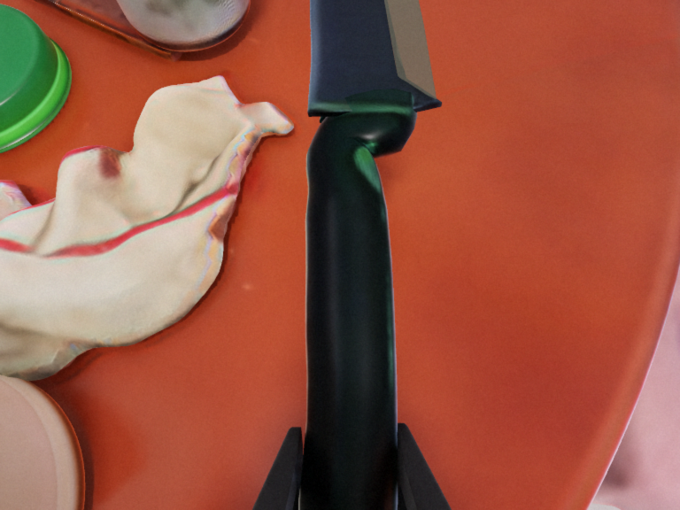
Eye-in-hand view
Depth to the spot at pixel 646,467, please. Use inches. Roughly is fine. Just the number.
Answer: 18
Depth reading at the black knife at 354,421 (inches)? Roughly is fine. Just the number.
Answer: 4
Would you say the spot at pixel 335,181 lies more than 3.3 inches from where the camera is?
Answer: yes
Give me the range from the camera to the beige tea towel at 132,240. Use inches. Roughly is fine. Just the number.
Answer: 8
